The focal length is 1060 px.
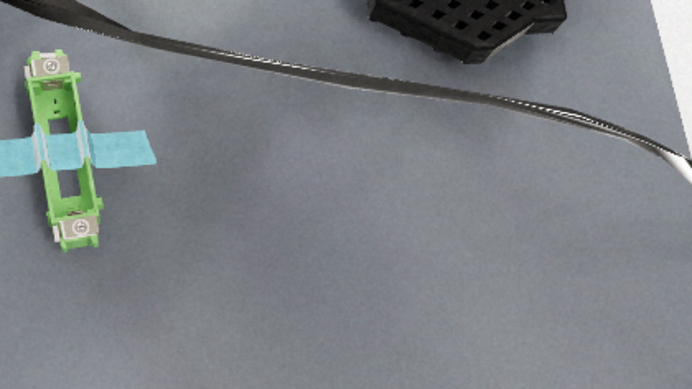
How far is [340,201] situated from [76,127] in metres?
0.117

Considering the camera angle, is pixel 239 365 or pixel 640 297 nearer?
pixel 239 365

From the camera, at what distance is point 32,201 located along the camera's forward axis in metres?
0.431

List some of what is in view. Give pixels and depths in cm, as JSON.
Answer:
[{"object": "blue tape strip", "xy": [66, 152], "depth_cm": 43.8}, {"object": "green battery holder", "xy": [53, 83], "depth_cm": 43.5}]

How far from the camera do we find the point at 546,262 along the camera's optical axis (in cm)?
47.2

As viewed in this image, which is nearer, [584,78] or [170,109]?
[170,109]

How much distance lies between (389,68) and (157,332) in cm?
15.8

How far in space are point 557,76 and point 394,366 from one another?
15.8cm

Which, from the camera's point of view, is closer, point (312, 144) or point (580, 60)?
point (312, 144)

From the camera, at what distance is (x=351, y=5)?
48.7 cm

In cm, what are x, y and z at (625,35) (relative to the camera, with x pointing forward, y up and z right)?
(51.3, 7.5, 13.2)

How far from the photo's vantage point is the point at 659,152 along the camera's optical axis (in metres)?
0.340

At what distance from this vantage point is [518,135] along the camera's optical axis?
0.486 meters

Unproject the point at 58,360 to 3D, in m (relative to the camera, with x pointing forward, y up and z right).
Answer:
(0.416, -0.066, -0.114)

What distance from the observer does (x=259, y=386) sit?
16.93 inches

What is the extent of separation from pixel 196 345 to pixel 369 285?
3.06 inches

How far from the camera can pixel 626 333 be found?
0.470m

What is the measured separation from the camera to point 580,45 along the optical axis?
506 mm
